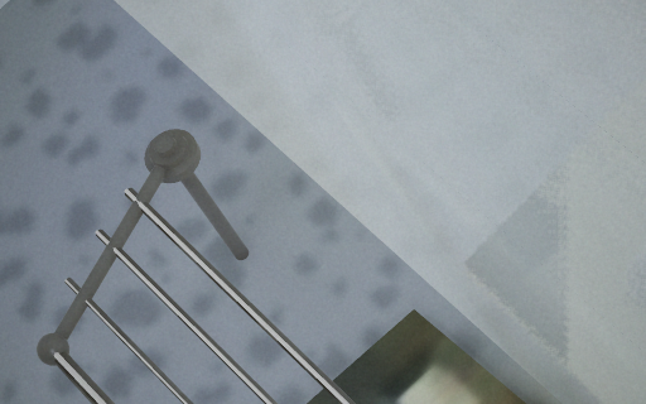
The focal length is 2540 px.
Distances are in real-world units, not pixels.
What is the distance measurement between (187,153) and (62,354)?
162 millimetres

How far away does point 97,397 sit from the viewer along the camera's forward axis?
1.63m

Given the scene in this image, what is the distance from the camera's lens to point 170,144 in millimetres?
1700

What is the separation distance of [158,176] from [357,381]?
196 millimetres

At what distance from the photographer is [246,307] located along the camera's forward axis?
162.9 centimetres

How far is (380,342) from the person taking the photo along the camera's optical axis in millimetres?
1740

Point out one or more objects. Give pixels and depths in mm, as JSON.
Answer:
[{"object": "metal rack", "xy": [170, 159], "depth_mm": 1701}]

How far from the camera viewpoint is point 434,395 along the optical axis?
67.20 inches

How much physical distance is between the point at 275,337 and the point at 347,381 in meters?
0.14

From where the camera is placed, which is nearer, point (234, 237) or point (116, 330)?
point (116, 330)

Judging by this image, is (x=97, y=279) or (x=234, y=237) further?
(x=234, y=237)

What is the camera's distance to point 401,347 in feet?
5.68

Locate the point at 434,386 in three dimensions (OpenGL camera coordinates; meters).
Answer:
(0.075, -0.125, -1.710)

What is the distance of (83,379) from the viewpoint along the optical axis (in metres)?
1.64

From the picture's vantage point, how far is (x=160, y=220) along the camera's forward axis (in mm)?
1684

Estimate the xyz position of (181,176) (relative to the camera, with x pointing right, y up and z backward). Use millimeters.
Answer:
(-95, 17, -1705)

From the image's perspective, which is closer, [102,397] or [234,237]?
[102,397]

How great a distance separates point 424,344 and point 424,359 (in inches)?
0.45
